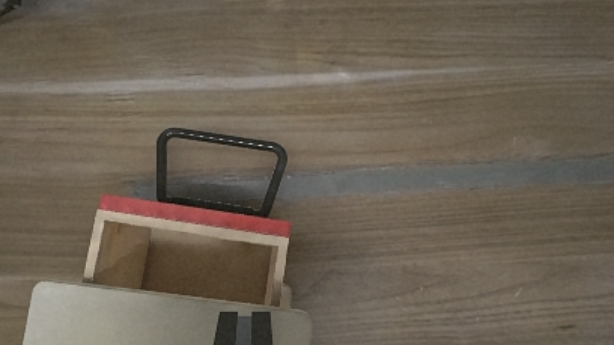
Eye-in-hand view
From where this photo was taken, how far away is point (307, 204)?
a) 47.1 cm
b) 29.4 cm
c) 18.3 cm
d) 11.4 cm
b
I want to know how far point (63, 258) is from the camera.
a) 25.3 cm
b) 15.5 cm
a
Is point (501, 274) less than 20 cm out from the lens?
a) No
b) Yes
a
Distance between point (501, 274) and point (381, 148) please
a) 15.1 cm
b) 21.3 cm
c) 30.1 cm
a
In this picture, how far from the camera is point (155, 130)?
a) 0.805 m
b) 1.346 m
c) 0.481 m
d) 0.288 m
d
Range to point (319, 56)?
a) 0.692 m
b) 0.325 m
b
